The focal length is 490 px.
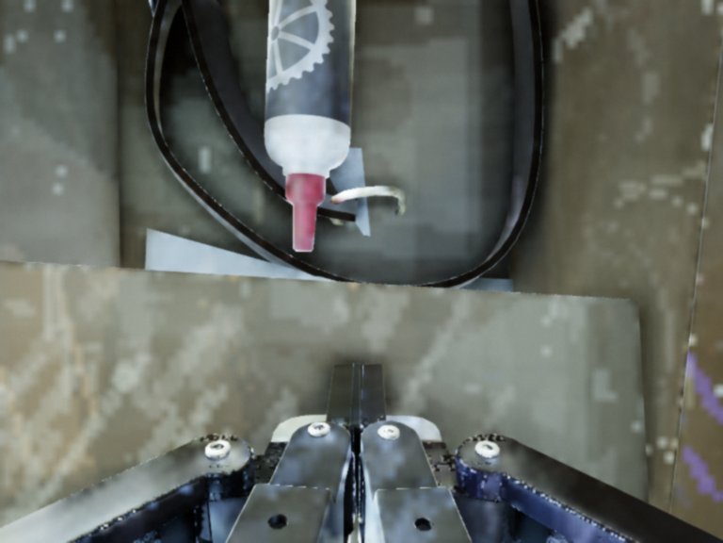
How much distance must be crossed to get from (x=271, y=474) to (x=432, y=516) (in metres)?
0.037

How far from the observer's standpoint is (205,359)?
139 millimetres

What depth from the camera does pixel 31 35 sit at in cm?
18.4

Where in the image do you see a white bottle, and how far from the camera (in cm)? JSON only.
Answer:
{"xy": [296, 29], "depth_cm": 20.4}

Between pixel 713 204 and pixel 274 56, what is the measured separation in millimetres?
170

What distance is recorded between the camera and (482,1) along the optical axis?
0.800 ft

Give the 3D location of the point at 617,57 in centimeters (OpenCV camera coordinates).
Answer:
(8.9, -7.4, 17.0)

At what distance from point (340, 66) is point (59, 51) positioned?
11.5cm

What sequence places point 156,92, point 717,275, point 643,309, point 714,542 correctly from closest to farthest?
1. point 714,542
2. point 717,275
3. point 643,309
4. point 156,92

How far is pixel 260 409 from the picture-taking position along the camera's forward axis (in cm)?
14.1

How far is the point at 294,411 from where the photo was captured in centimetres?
14.2

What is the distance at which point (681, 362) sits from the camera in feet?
0.467

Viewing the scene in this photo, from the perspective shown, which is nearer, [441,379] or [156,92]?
[441,379]

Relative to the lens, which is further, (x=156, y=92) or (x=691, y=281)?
(x=156, y=92)

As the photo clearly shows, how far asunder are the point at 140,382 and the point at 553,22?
0.217m

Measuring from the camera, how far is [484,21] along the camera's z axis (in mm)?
245

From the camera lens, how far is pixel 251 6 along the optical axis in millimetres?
242

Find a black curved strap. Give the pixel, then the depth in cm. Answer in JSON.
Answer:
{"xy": [237, 115], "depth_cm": 22.9}

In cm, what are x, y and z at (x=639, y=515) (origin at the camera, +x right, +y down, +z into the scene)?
(4.1, 3.6, 7.2)
